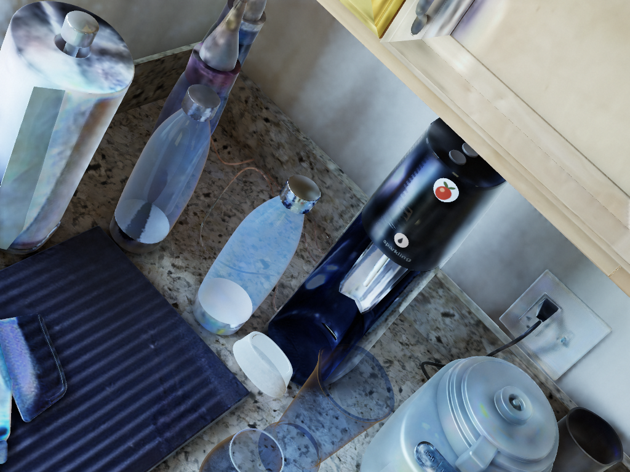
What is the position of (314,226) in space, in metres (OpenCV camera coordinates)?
(-0.001, -0.016, 1.517)

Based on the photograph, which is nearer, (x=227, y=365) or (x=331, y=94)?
(x=227, y=365)

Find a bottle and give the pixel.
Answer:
(263, 229)

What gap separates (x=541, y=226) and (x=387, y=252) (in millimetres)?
311

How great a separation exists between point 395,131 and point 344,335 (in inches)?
12.59

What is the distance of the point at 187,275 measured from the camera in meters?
1.33

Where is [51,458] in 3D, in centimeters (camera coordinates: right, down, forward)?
(-29.4, 24.9, 104.1)

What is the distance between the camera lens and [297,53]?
1456 millimetres

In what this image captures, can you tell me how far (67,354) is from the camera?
1.13 meters

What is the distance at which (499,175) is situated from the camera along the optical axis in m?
1.06

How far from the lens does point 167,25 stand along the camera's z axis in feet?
4.62

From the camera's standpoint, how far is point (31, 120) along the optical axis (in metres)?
1.03

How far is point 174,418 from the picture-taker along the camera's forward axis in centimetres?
114.4

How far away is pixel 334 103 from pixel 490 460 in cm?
60.0

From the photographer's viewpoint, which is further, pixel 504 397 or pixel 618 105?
pixel 504 397

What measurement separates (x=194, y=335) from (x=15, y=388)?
0.847 feet

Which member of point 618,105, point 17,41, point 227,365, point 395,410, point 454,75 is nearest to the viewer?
point 618,105

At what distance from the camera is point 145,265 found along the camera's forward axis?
130.4 cm

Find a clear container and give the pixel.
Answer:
[360, 402]
